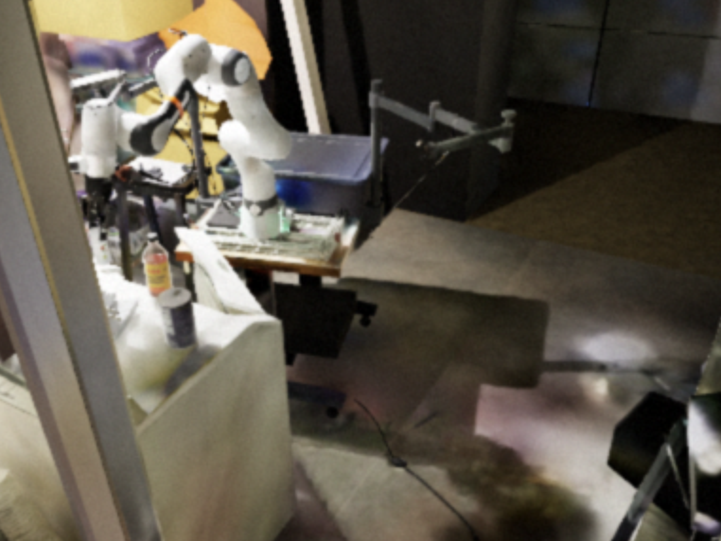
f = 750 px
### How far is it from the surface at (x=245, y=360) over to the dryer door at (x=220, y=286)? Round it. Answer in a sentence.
The distance of the surface at (x=245, y=360) from the dryer door at (x=220, y=286) is about 1 foot.

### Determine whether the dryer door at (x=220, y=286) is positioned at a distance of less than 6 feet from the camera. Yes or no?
no

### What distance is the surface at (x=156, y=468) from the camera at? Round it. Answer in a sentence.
The surface at (x=156, y=468) is at a depth of 6 feet.

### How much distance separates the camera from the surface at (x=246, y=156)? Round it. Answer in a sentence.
The surface at (x=246, y=156) has a depth from the camera of 8 feet.

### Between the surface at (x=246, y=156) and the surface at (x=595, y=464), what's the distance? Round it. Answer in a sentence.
distance from the surface at (x=246, y=156) to the surface at (x=595, y=464) is roughly 5 feet

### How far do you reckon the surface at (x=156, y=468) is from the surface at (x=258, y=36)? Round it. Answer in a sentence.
Going straight from the surface at (x=156, y=468) to the surface at (x=258, y=36) covers 8 feet.

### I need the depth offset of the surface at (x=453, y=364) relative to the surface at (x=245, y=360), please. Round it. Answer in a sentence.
Measured from the camera, the surface at (x=453, y=364) sits behind the surface at (x=245, y=360) by 4 feet.

